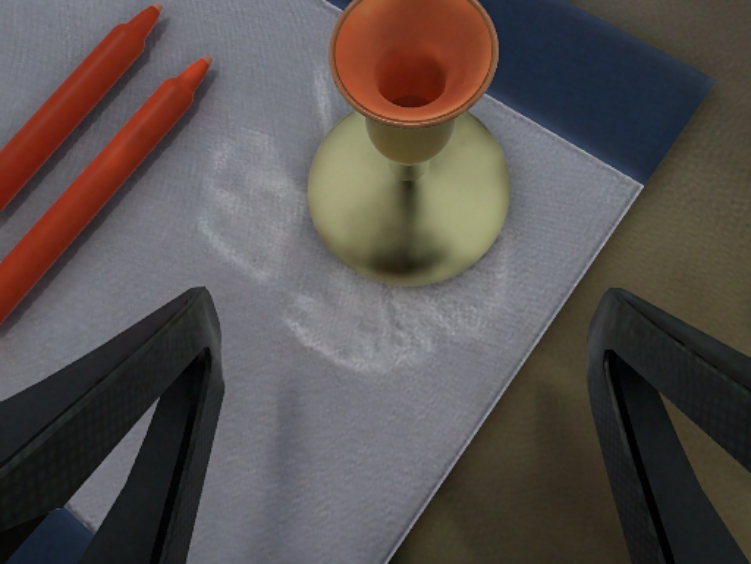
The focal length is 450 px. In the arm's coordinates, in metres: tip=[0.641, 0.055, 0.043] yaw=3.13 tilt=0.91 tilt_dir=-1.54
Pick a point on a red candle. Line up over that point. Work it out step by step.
Red candle: at (165, 110)
Where the gripper would land: (402, 337)
Gap right in the image ≈ -0.083 m
Gap up in the image ≈ 0.081 m
Image right, in the arm's axes = (cos(yaw), sin(yaw)) = (cos(3.13), sin(3.13)) = (-1.000, 0.012)
Image up, in the arm's axes = (-sin(yaw), cos(yaw)) = (-0.012, -1.000)
Move = gap right * image right + gap up * image up = -0.083 * (-1.000, 0.012) + 0.081 * (-0.012, -1.000) = (0.082, -0.082) m
Goal = tip + move = (0.641, 0.055) + (0.082, -0.082) = (0.723, -0.027) m
Distance to move = sqrt(0.082^2 + (-0.082)^2) = 0.116 m
Lined up to begin with (within 0.02 m)? 0.116 >= 0.02, so no
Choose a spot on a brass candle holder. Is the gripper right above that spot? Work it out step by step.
Brass candle holder: at (429, 157)
Where the gripper would land: (402, 337)
Gap right in the image ≈ 0.008 m
Gap up in the image ≈ 0.042 m
Image right, in the arm's axes = (cos(yaw), sin(yaw)) = (cos(3.13), sin(3.13)) = (-1.000, 0.012)
Image up, in the arm's axes = (-sin(yaw), cos(yaw)) = (-0.012, -1.000)
Move = gap right * image right + gap up * image up = 0.008 * (-1.000, 0.012) + 0.042 * (-0.012, -1.000) = (-0.009, -0.042) m
Goal = tip + move = (0.641, 0.055) + (-0.009, -0.042) = (0.632, 0.013) m
Distance to move = sqrt((-0.009)^2 + (-0.042)^2) = 0.043 m
Lined up (within 0.02 m)? 0.043 >= 0.02, so no
